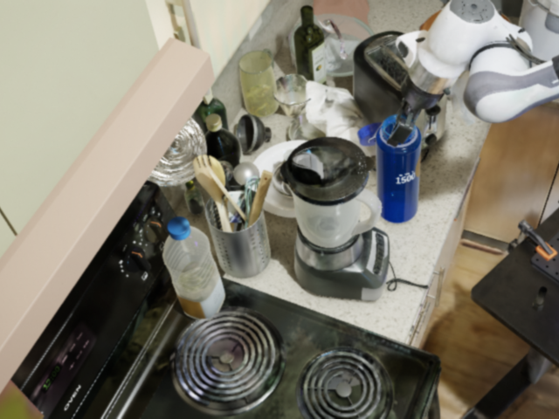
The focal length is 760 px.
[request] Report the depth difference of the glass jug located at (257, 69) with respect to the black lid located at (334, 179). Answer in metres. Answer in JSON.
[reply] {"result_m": 0.54}
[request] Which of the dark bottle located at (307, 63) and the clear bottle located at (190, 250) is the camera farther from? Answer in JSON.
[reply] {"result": "dark bottle"}
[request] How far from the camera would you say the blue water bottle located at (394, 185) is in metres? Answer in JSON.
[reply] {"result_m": 1.59}
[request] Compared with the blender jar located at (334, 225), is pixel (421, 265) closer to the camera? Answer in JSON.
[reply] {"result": false}
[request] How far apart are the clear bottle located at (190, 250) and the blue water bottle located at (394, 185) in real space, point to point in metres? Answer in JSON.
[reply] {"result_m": 0.47}
